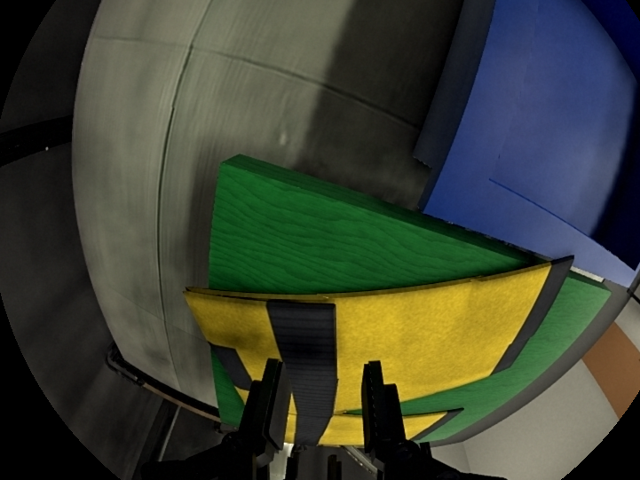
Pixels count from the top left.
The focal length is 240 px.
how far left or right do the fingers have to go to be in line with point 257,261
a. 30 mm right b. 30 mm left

b

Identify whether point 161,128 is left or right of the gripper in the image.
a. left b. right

a

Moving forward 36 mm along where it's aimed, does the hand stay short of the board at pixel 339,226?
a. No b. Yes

a

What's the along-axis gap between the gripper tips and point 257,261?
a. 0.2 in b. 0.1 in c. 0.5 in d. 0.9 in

d

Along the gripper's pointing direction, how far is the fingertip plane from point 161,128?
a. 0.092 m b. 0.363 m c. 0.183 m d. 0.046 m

a

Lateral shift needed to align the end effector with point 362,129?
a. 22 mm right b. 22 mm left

a

